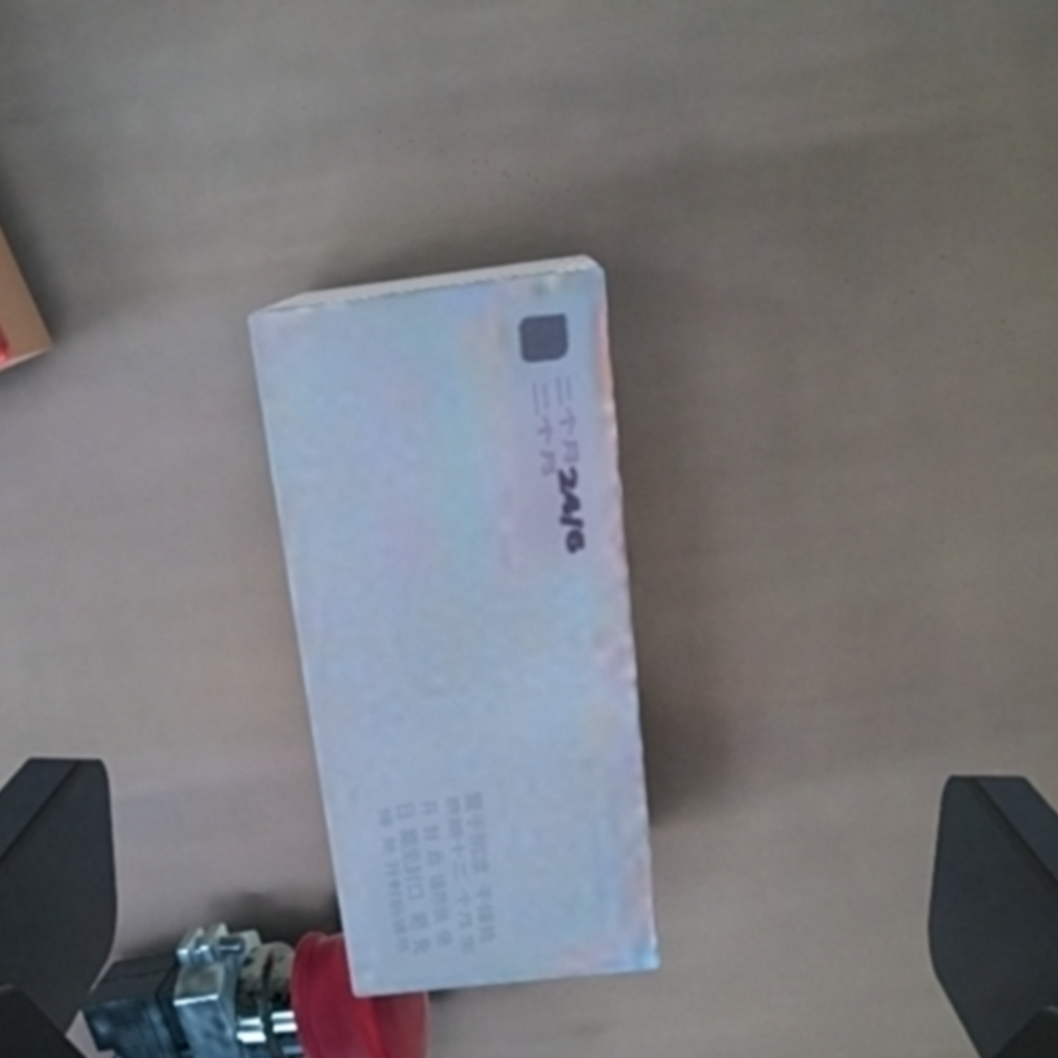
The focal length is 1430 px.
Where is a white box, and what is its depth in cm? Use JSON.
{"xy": [427, 678], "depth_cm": 24.9}
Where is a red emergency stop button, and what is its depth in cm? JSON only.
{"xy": [159, 1020], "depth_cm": 31.2}
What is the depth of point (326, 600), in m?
0.246
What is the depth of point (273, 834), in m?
0.323
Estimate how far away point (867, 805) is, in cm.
31.7
